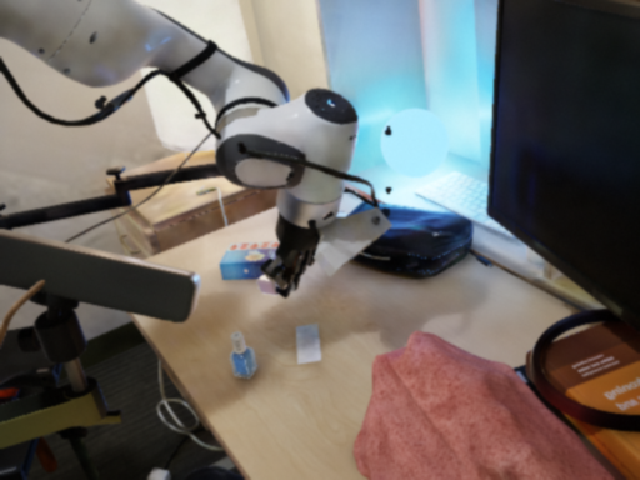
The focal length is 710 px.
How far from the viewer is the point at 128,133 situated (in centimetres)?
219.4

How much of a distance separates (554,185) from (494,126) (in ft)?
0.465

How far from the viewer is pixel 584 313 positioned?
908mm

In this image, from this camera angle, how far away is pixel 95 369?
2.389 meters

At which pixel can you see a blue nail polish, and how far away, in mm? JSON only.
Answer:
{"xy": [244, 365], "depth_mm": 1025}

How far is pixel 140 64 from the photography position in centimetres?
79.1

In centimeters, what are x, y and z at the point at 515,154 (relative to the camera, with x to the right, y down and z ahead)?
(25.5, -11.1, 92.0)

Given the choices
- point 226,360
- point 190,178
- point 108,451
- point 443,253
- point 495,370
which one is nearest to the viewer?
point 495,370

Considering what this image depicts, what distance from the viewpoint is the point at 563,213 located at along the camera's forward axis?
2.769 ft

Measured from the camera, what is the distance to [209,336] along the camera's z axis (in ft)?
3.757

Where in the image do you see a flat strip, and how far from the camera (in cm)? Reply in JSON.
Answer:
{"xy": [306, 340], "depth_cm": 109.1}

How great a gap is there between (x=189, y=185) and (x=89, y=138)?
495 mm

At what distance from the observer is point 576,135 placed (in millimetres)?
790

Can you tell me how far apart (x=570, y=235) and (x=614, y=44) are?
0.232 meters

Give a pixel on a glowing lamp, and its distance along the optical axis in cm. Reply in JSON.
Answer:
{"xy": [421, 134], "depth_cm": 142.9}

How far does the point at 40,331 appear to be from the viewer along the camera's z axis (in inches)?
17.62

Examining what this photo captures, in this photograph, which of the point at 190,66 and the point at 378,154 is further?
the point at 378,154

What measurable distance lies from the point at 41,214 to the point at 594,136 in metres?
0.953

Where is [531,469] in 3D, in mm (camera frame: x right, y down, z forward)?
(175, 189, 582)

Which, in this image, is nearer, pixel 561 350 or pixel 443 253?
pixel 561 350
